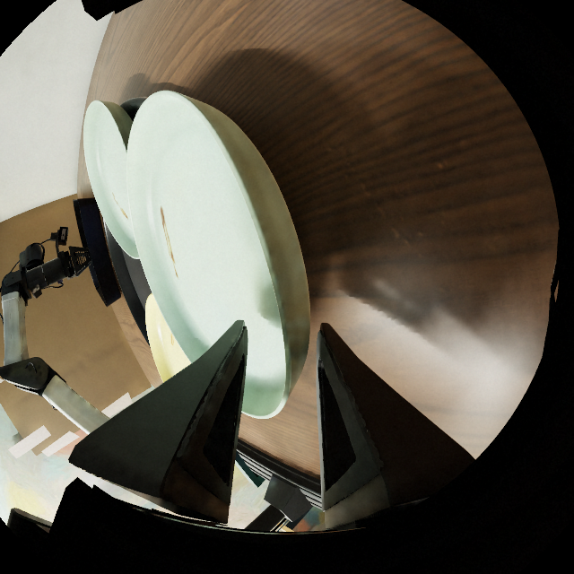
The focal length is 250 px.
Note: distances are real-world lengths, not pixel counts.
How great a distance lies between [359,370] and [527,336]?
7.5cm

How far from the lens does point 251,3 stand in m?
0.075

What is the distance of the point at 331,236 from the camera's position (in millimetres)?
112

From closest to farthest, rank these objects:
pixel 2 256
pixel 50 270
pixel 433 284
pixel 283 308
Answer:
pixel 283 308
pixel 433 284
pixel 50 270
pixel 2 256

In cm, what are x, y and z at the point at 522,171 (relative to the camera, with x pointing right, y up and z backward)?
(7.7, 3.8, -5.1)

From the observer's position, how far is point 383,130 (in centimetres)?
7.7

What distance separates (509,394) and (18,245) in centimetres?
116.1

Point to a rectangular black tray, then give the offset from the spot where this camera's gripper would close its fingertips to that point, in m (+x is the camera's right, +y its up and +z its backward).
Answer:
[105,272], offset (-0.409, 0.053, -0.368)

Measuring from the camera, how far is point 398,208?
0.087m

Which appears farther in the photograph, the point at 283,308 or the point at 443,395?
the point at 443,395

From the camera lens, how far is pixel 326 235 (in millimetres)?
113

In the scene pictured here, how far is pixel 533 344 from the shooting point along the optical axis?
0.212 feet

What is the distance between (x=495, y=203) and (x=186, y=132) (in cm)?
13.5

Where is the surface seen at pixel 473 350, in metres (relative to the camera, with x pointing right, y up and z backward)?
(0.079, -0.027, -0.084)

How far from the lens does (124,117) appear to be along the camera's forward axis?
14.6 centimetres

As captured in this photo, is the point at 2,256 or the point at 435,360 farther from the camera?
the point at 2,256

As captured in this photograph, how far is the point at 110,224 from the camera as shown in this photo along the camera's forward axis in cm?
27.8

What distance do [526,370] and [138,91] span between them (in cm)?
36.2
